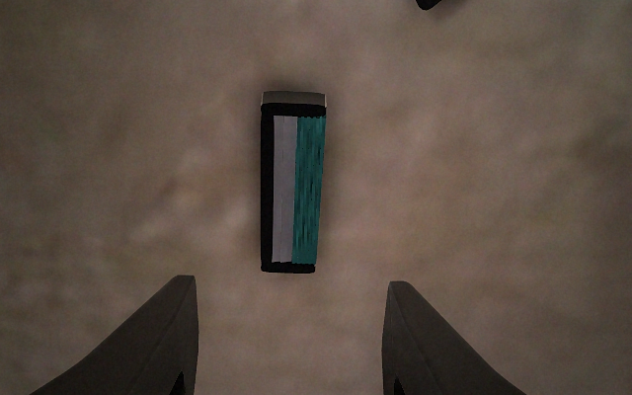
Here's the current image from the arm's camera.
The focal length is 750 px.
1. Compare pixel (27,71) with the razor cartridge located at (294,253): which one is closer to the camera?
pixel (27,71)
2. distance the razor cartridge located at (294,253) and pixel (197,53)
about 44 mm
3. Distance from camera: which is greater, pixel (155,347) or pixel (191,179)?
pixel (191,179)
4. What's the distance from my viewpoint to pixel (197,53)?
about 121 mm
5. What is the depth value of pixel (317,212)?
about 138 mm
